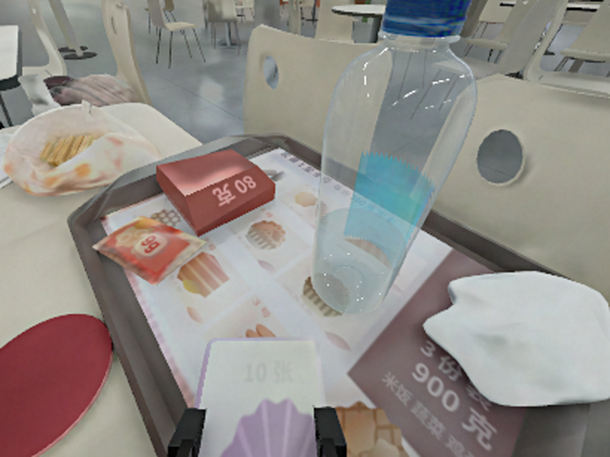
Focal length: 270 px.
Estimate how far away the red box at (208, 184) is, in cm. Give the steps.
True span ≈ 10.1 cm
Endpoints: (172, 203), (252, 163)
Span in pixels = √((252 − 172)² + (203 − 163)²) = 89 px
Depth = focal length × true span / span in pixels = 270 × 10.1 / 89 = 30.6 cm
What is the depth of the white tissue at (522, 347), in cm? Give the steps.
True span ≈ 8.9 cm
Endpoints: (518, 272), (526, 406)
Span in pixels = √((526 − 518)² + (406 − 272)²) = 134 px
Depth = focal length × true span / span in pixels = 270 × 8.9 / 134 = 17.9 cm
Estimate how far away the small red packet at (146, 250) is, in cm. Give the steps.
True span ≈ 5.6 cm
Endpoints: (133, 272), (162, 223)
Span in pixels = √((162 − 133)² + (272 − 223)²) = 57 px
Depth = focal length × true span / span in pixels = 270 × 5.6 / 57 = 26.5 cm
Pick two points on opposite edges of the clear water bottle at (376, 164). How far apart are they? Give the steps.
True span ≈ 6.2 cm
Endpoints: (323, 145), (440, 189)
Span in pixels = √((440 − 323)² + (189 − 145)²) = 125 px
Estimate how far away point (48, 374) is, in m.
0.183
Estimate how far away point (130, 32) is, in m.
0.970
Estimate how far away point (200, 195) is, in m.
0.275
